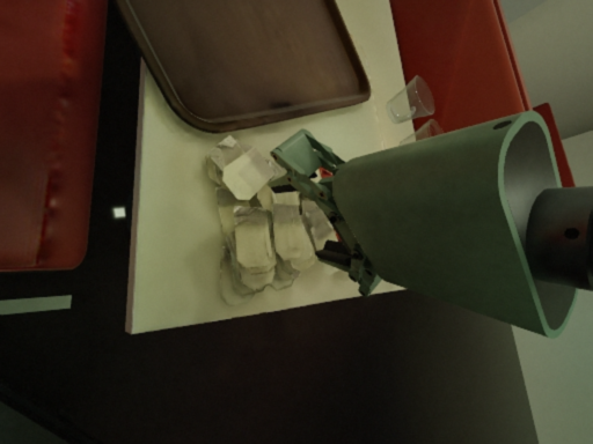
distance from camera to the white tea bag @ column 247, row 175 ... 278 mm
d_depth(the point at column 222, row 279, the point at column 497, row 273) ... 161 mm
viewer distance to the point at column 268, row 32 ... 394 mm
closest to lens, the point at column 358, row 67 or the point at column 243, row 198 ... the point at column 243, row 198
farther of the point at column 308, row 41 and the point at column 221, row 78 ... the point at column 308, row 41
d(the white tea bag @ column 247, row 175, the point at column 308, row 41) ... 324 mm
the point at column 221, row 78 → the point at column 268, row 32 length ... 136 mm
